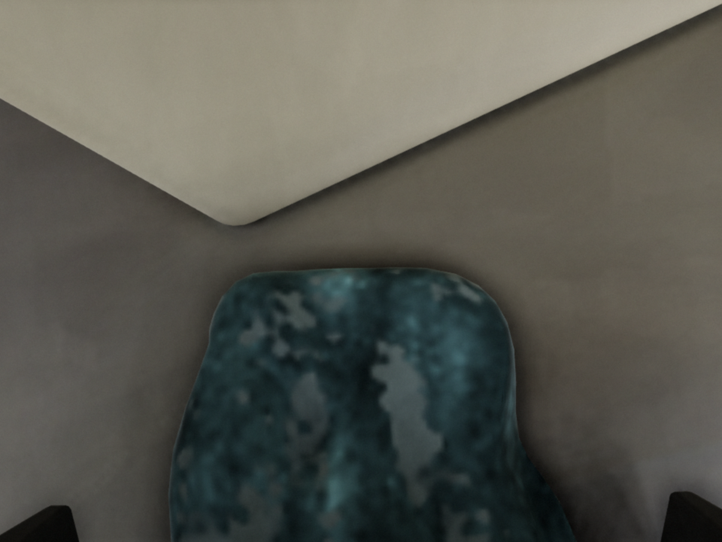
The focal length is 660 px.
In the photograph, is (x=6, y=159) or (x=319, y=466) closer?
(x=319, y=466)

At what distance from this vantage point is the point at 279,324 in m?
0.102

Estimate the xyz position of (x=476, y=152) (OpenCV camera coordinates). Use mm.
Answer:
(22, -23, 128)

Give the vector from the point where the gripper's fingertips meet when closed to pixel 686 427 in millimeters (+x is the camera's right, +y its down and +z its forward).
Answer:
(54, -14, 9)

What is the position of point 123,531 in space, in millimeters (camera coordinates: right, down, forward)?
(-43, 47, 123)

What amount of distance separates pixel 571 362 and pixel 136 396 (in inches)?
3.20

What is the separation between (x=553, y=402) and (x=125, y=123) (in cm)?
8.3

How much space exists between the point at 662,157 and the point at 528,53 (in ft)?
0.115

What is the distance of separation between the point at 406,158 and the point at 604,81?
0.041 m

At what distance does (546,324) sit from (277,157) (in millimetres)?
56

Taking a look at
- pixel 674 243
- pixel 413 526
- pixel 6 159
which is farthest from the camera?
pixel 6 159

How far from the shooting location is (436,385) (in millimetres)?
101

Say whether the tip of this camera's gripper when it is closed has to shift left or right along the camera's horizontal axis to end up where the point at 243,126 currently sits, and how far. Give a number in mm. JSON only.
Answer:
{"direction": "left", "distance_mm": 18}

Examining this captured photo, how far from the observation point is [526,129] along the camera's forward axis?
0.418 ft

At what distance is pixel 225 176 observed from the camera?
0.345ft

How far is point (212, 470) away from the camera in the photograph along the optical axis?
0.096 meters

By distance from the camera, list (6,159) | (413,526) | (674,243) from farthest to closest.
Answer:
(6,159) > (674,243) > (413,526)

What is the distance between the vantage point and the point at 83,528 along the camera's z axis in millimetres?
124

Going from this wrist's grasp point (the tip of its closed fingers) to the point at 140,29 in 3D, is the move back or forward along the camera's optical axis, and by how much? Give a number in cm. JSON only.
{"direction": "back", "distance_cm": 3.8}

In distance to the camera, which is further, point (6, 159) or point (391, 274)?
point (6, 159)

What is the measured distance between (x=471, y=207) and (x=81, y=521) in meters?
0.093

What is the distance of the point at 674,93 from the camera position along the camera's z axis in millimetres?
125

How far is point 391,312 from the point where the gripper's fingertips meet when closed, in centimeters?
3.4

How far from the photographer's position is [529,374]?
118 millimetres

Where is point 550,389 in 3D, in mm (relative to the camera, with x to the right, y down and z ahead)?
(34, 21, 117)

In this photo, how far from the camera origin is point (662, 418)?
0.113 meters
